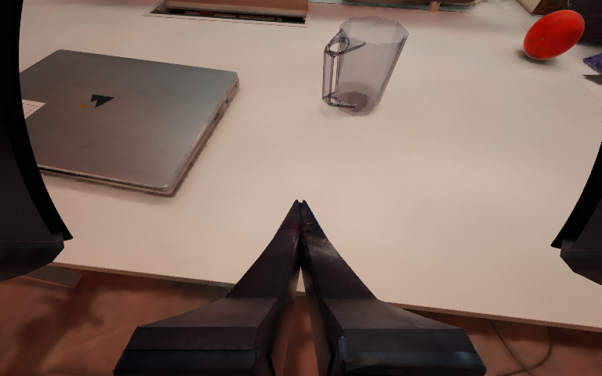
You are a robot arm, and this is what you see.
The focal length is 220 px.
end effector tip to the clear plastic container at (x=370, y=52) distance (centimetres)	23
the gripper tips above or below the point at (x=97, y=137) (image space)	below
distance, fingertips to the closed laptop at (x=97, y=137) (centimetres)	30
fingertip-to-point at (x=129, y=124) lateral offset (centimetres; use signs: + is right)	-22
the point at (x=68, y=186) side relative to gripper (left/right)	left
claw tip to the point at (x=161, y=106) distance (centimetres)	29
